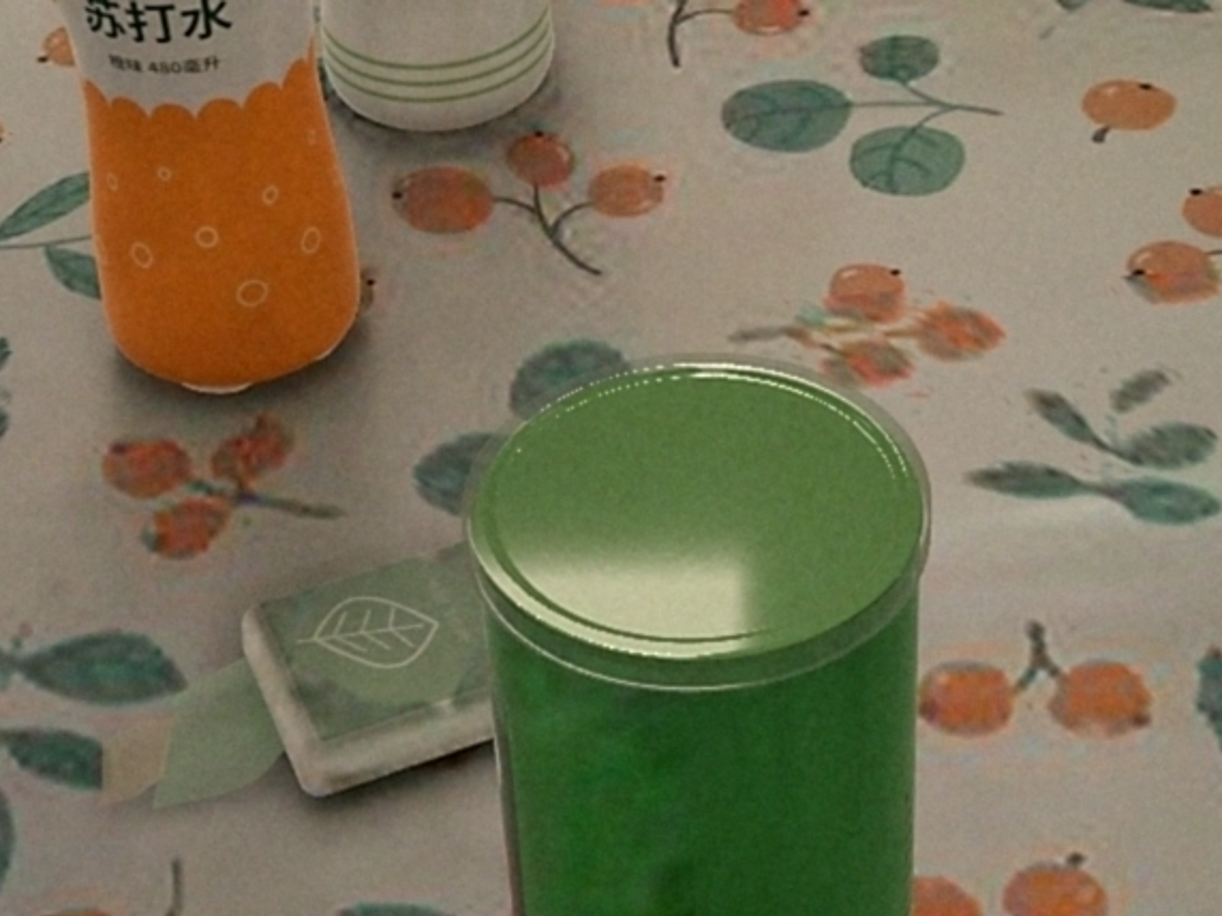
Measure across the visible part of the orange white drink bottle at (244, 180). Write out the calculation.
Actual size ≈ 6.1 cm
Edges: (92, 204), (340, 166)
Size in pixels = √((340 - 92)² + (204 - 166)²) = 251 px
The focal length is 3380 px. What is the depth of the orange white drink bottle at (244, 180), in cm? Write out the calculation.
Depth = focal length × actual size / size in pixels = 3380 × 6.1 / 251 = 82.1 cm
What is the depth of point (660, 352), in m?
0.84
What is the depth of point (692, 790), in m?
0.49
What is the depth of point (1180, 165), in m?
0.88
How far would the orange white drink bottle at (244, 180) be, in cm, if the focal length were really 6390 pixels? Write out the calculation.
Depth = focal length × actual size / size in pixels = 6390 × 6.1 / 251 = 155.3 cm
